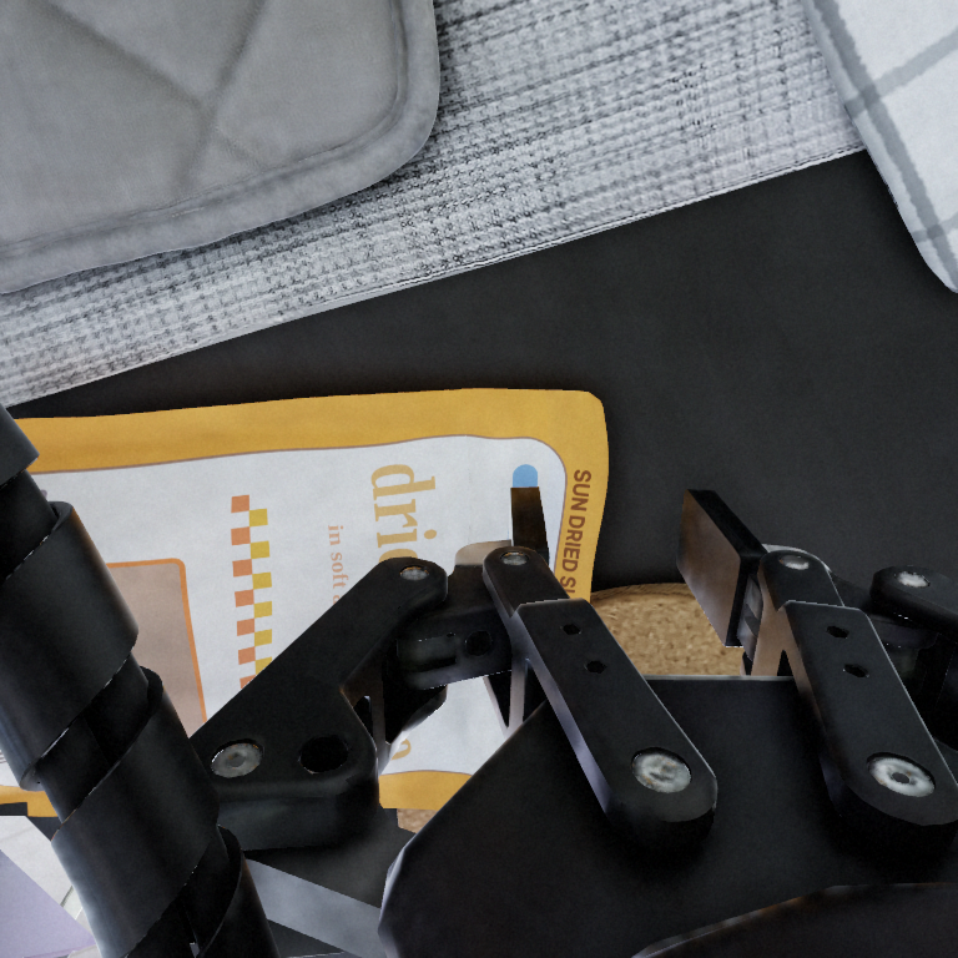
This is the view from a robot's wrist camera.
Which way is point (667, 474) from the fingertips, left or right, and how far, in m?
That's 0.025m right.
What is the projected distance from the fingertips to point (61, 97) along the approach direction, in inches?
That'd be 0.9in.
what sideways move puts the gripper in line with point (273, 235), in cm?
It's 8.8cm left.
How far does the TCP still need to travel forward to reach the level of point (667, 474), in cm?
Approx. 3.5cm.
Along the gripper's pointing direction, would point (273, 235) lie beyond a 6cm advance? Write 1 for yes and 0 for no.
0
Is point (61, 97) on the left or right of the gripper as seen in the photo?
Hmm, left.
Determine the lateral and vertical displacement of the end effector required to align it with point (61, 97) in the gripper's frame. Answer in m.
Shift 0.131m left and 0.099m up.
